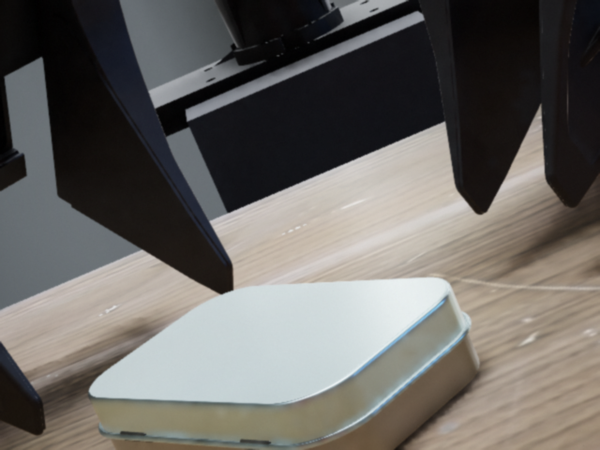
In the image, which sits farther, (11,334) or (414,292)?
(11,334)

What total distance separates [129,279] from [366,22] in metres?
0.336

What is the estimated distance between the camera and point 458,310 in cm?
37.0

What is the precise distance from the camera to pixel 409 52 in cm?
84.0

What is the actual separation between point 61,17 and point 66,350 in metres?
0.122

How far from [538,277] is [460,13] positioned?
0.245 feet

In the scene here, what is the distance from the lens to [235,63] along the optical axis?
0.904m

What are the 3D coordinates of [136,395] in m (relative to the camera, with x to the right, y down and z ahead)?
(-0.040, 0.042, 0.387)

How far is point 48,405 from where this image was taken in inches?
18.87

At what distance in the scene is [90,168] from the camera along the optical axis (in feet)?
1.597

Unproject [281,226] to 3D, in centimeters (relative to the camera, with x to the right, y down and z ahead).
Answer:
(-0.7, 0.1, 56.2)

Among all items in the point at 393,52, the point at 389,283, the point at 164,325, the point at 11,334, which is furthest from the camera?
the point at 393,52

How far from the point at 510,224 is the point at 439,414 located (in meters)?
0.117

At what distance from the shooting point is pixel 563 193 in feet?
1.315

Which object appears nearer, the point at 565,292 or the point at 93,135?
the point at 565,292

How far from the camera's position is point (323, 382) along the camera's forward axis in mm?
345

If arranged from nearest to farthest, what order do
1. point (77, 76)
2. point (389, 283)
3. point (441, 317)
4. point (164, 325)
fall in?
1. point (441, 317)
2. point (389, 283)
3. point (77, 76)
4. point (164, 325)

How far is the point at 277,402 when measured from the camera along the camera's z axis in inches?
13.58

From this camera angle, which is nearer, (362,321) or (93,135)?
(362,321)

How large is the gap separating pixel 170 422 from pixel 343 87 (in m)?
0.483

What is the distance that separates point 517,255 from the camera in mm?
437

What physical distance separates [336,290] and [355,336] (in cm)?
3.8

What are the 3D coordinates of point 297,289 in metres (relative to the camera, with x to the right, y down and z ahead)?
(-0.001, 0.017, 0.414)
